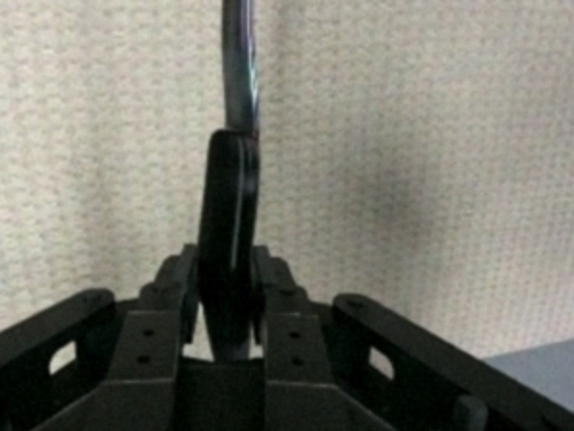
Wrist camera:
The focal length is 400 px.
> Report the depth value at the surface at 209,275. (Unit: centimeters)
13.2 cm
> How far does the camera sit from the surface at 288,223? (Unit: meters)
0.254 m
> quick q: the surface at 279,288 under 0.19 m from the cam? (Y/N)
Y
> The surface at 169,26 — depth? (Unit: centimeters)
19.2 cm
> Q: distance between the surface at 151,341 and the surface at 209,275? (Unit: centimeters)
5.4 cm
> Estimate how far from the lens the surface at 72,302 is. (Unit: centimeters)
9.8 cm
